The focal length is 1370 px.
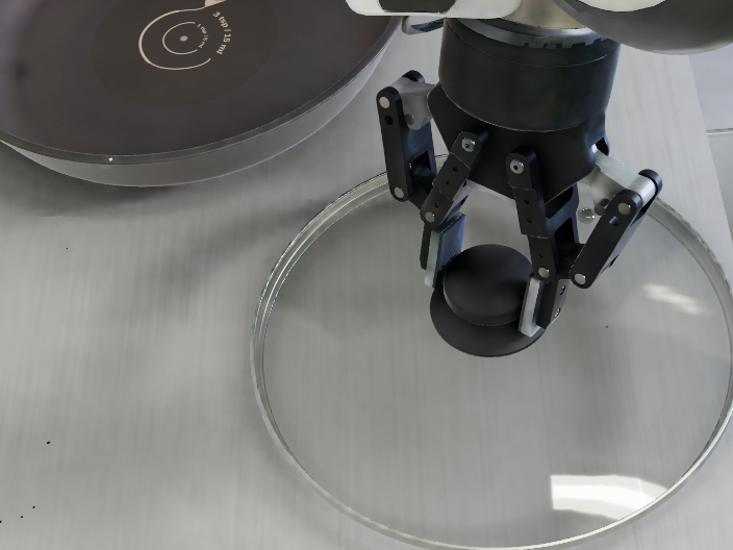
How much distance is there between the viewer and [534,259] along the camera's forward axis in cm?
63.1

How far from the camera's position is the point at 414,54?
0.869 meters

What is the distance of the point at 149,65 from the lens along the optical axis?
87.9cm

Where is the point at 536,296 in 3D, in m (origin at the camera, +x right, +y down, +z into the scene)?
(0.079, 0.010, 0.642)

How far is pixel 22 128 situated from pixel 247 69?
14.6 centimetres

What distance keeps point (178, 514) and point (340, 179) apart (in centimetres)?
23.1

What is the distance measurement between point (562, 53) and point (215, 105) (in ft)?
1.147

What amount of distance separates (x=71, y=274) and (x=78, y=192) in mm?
63

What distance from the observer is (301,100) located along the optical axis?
84.8 centimetres

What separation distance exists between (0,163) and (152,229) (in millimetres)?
119

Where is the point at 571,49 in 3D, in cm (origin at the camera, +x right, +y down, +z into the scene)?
(8.1, -8.9, 54.7)

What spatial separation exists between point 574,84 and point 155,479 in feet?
0.982

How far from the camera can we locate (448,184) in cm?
63.3

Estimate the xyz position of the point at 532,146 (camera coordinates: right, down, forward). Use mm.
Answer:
(72, -56, 600)

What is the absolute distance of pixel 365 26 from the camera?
0.879 metres

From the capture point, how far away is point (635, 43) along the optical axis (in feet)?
1.371

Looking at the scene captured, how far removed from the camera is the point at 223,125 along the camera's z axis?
0.841 m

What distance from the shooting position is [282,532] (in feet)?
2.217
